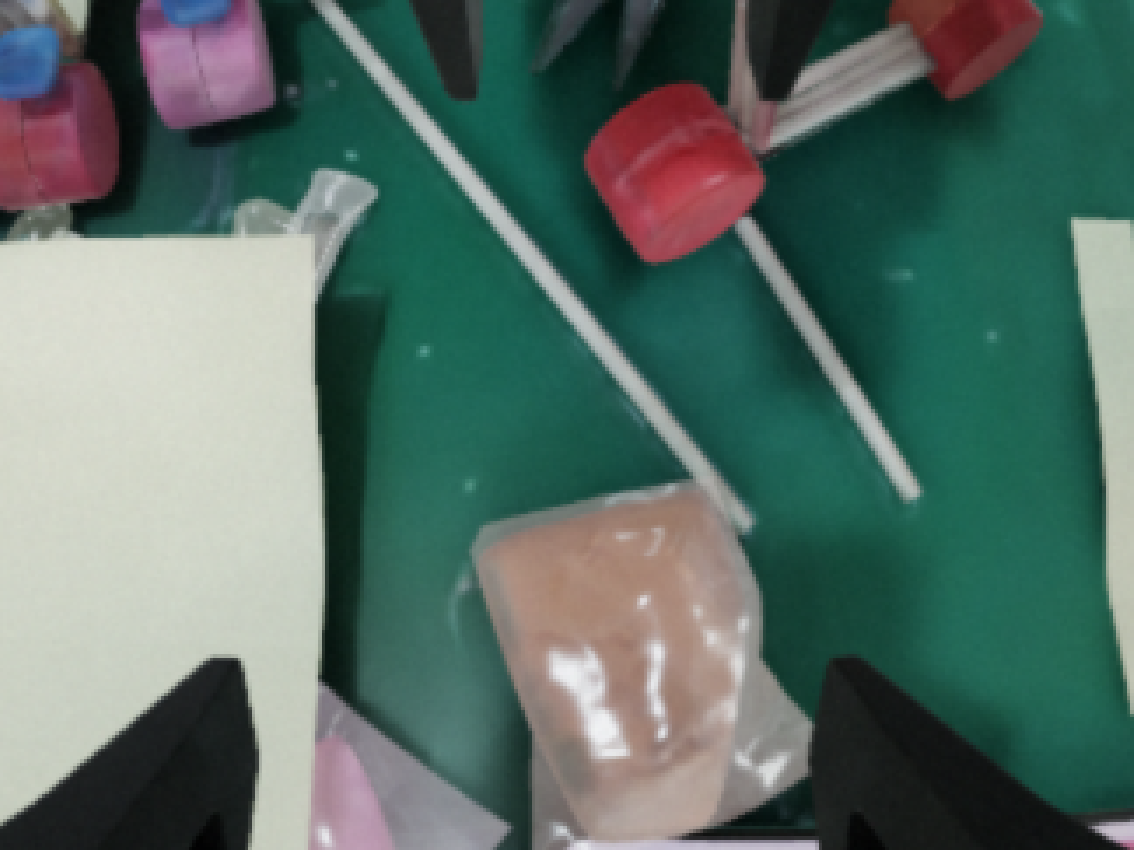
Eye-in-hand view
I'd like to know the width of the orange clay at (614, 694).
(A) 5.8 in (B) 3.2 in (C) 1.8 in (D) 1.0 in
C
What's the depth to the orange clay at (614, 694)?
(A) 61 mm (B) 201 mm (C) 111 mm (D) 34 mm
B
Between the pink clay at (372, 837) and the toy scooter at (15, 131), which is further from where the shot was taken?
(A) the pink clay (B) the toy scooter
B
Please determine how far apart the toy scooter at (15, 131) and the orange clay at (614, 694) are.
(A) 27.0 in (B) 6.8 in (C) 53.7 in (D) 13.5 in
B
